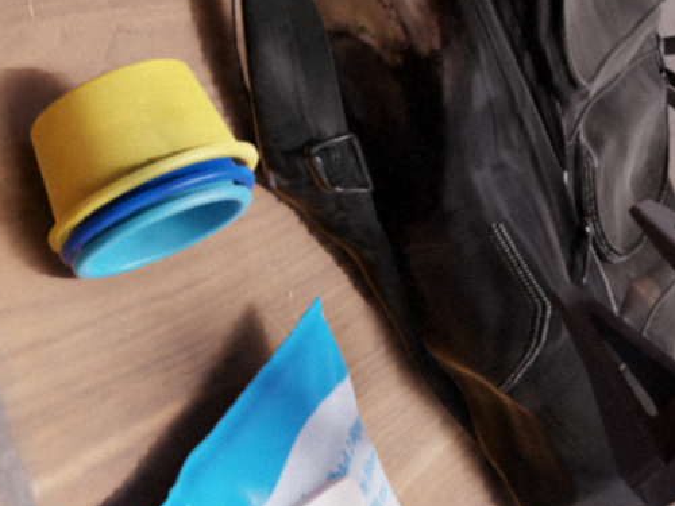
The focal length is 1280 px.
Query: What's the range from the camera to the yellow round container near (83,165) (millimetres)? Digits only.
Result: 463
Query: Is the spot at pixel (245,263) or the spot at pixel (459,420) the nearer one?
Result: spot at pixel (245,263)
Query: Compare the depth of the spot at pixel (12,296) and the spot at pixel (278,128). Which is farther?
Result: spot at pixel (278,128)
Query: What's the distance from my viewpoint to the spot at pixel (508,178) (millimetres)? Digits only.
Result: 685
Query: How far back from the lens is the spot at pixel (641,356) (millimetres)? Digits only.
Result: 510
Query: Please report the distance between the lens and the spot at pixel (323,8). Use millimetres. Digits only.
Result: 708
